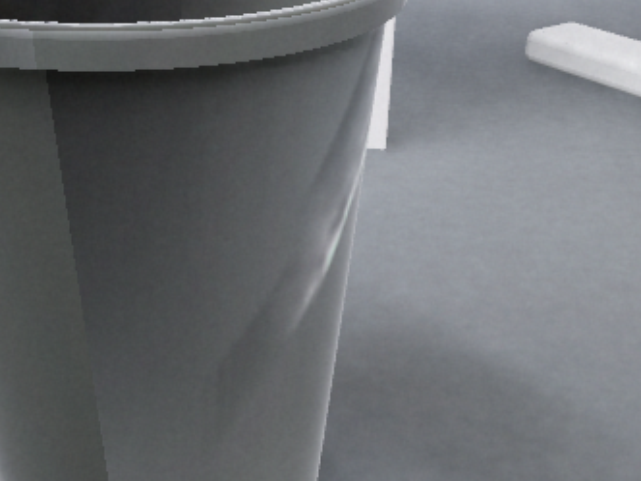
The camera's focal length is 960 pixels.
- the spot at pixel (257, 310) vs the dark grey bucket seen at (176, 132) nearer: The dark grey bucket seen at (176, 132)
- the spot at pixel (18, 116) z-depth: 10 in
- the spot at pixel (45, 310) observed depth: 11 in
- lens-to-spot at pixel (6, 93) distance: 10 in
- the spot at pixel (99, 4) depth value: 15 in
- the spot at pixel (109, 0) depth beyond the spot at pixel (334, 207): 3 in
